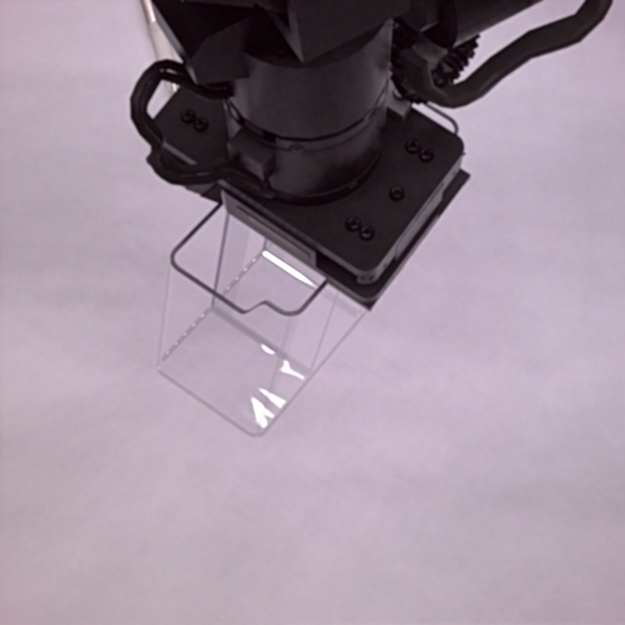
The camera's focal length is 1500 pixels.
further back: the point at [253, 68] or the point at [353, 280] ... the point at [353, 280]
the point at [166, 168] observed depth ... 48.8cm
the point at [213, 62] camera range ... 44.6cm
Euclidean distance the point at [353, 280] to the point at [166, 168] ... 9.9cm
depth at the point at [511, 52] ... 50.5cm
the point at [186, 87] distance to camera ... 47.5cm
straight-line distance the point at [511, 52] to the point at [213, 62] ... 11.4cm
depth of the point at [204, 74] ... 44.9cm
